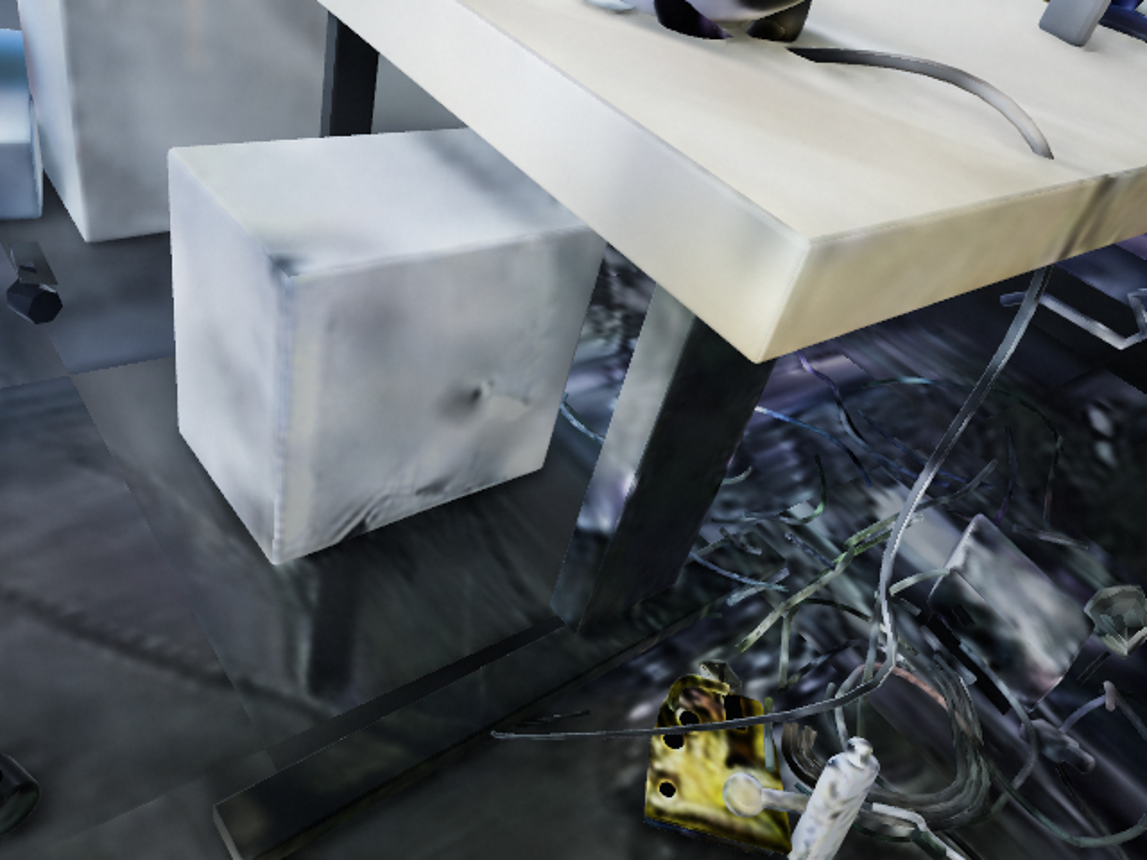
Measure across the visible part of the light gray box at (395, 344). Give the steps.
True size ≈ 46.5 cm
Edges: (175, 359), (580, 332)
Size in the image = √((580 - 175)² + (359 - 332)²) = 406 px
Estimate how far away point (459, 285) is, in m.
0.917
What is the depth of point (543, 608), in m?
1.056
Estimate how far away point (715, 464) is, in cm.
94.9
